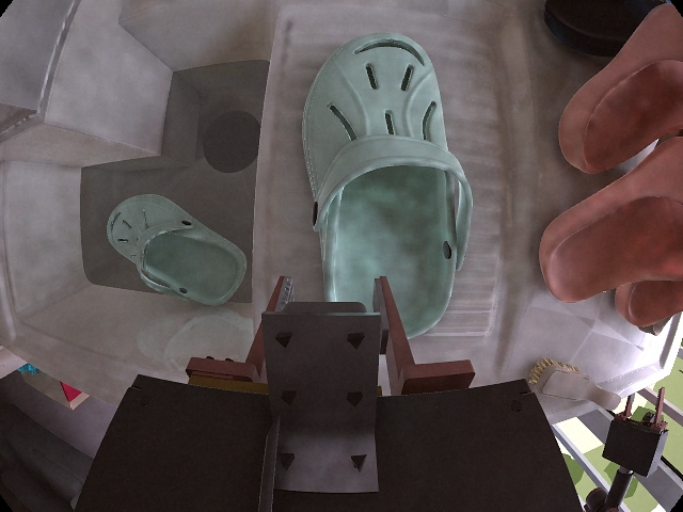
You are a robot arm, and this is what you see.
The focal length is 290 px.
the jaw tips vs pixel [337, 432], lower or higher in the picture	Higher
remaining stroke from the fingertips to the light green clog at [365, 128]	37 mm
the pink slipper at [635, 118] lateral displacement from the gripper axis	Right: 276 mm
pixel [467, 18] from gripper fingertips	297 mm
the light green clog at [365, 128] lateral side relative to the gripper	Right
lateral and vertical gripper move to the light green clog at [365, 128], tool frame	Right: 18 mm, up: 85 mm
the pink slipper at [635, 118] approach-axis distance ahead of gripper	55 mm
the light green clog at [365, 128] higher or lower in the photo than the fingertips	Higher
